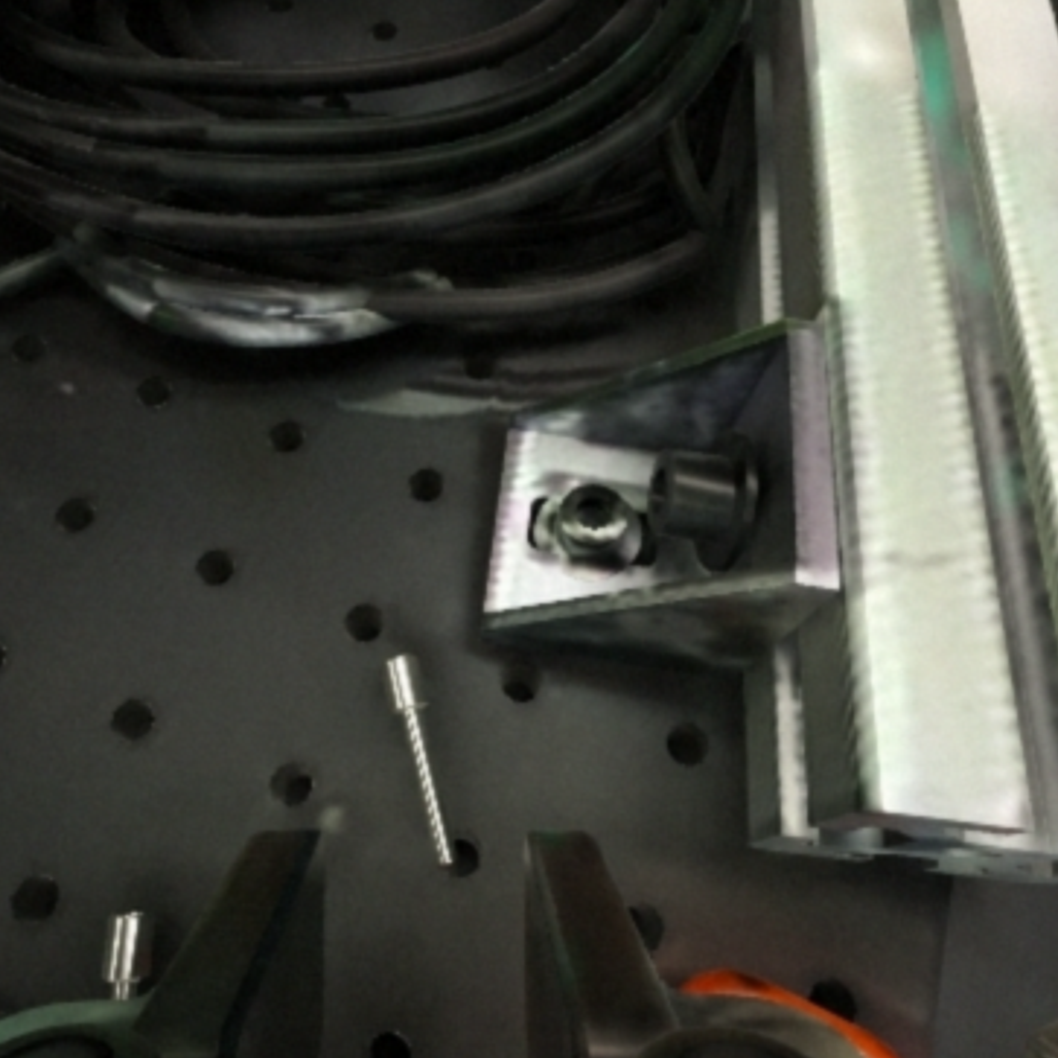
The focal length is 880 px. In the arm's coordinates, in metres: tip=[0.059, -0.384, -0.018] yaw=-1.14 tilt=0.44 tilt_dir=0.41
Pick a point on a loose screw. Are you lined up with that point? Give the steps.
Loose screw: pixel (409, 703)
Where the gripper would land: (432, 917)
Offset right in the picture ≈ -0.003 m
Offset up in the picture ≈ 0.027 m
Picture right, in the arm's axes = (cos(yaw), sin(yaw)) = (cos(-1.14), sin(-1.14)) = (0.418, -0.909)
Picture up, in the arm's axes = (-sin(yaw), cos(yaw)) = (0.909, 0.418)
Move = offset right * picture right + offset up * picture up = -0.003 * (0.418, -0.909) + 0.027 * (0.909, 0.418) = (0.023, 0.014) m
Goal = tip + move = (0.059, -0.384) + (0.023, 0.014) = (0.082, -0.370) m
Length of the move = sqrt(0.023^2 + 0.014^2) = 0.027 m
Lined up (within 0.02 m)? 0.027 >= 0.02, so no
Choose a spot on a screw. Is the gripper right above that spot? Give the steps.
Screw: pixel (123, 948)
Where the gripper would land: (432, 917)
Offset right in the picture ≈ -0.038 m
Offset up in the picture ≈ -0.004 m
Picture right, in the arm's axes = (cos(yaw), sin(yaw)) = (cos(-1.14), sin(-1.14)) = (0.418, -0.909)
Picture up, in the arm's axes = (-sin(yaw), cos(yaw)) = (0.909, 0.418)
Move = offset right * picture right + offset up * picture up = -0.038 * (0.418, -0.909) + (-0.004) * (0.909, 0.418) = (-0.020, 0.033) m
Goal = tip + move = (0.059, -0.384) + (-0.020, 0.033) = (0.039, -0.351) m
Length of the move = sqrt((-0.020)^2 + 0.033^2) = 0.039 m
Lined up (within 0.02 m)? 0.039 >= 0.02, so no
